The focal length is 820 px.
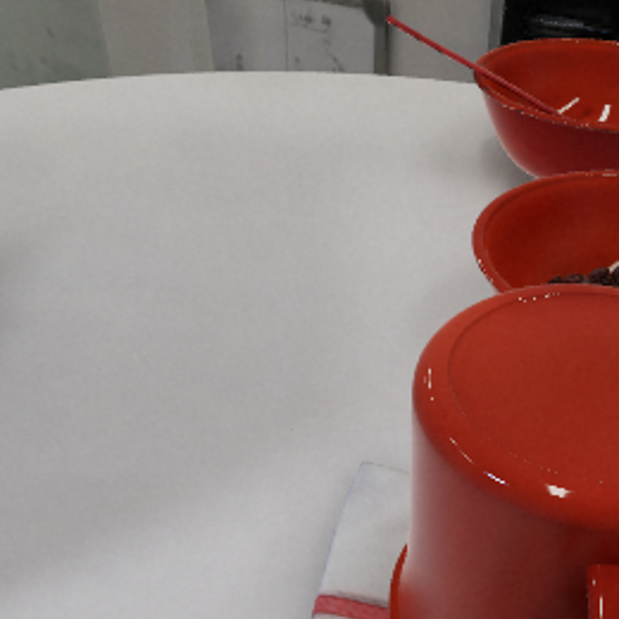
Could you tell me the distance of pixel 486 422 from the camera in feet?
0.52

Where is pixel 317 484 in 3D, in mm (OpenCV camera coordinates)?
(3, 67, 310)

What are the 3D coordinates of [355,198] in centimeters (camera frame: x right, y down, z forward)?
(3.0, -6.3, 51.8)

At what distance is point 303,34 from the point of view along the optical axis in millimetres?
1471

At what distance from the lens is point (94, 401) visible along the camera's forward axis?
1.187 ft

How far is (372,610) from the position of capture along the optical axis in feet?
0.81

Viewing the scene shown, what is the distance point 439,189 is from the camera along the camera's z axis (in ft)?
1.73

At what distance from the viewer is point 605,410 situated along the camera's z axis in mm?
160

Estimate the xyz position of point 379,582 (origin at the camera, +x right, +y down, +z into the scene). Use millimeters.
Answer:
(22, 88, 257)

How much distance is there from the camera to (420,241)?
47.0cm

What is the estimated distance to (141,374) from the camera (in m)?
0.38

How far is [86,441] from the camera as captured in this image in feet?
1.11

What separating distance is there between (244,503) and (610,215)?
232mm
